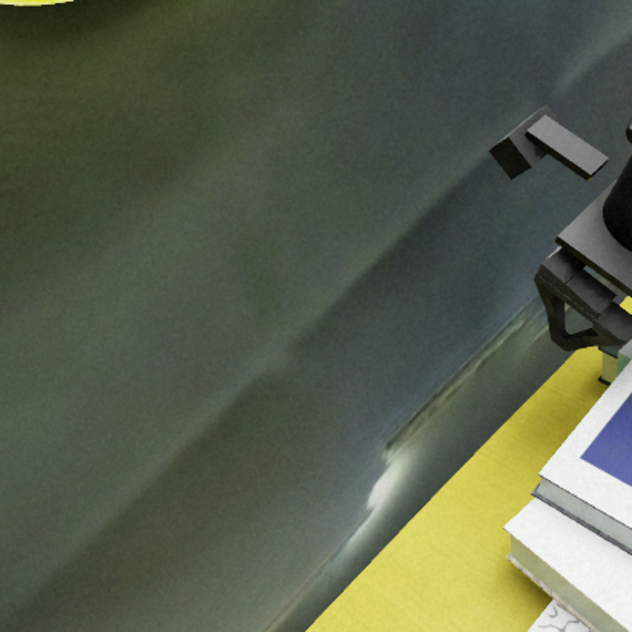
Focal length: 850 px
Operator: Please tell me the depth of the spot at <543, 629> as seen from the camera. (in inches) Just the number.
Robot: 20.9
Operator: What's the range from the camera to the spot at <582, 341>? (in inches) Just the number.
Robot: 21.7
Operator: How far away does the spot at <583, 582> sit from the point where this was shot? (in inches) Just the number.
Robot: 19.9
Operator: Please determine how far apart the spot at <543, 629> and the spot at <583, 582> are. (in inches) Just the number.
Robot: 1.8
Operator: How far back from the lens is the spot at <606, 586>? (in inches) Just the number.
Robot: 19.8
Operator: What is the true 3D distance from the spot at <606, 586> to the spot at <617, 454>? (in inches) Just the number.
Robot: 3.0
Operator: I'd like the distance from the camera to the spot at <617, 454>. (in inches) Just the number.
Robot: 20.7
